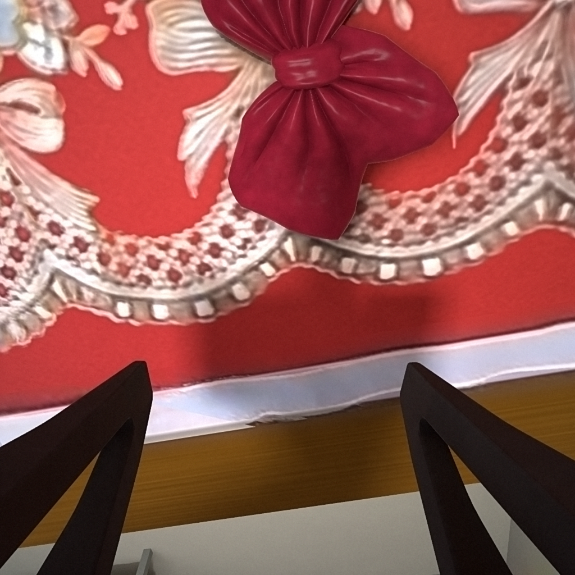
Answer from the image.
Question: Which object lies further away from the lens, the dark red bow at <352, 103> or the surface at <538, 488>?
Answer: the dark red bow at <352, 103>

Question: what depth is the surface at <425, 161> at
Give it in cm.
Answer: 16.1 cm

Question: Relative to the camera, is the surface at <46, 39> farther off than the surface at <157, 475>?
Answer: no

Question: What's the distance to the surface at <19, 193> from the camera position in cm?
Answer: 16.3 cm

Question: Report the point-to-point distance between the surface at <19, 193> and the dark red bow at <352, 103>. Give it in cm.
Answer: 14.2 cm

Question: From this vantage point, how far off is the surface at <51, 379> in cm?
Answer: 20.3 cm

Question: What's the camera depth reading for the surface at <74, 157> in cm?
Answer: 15.7 cm

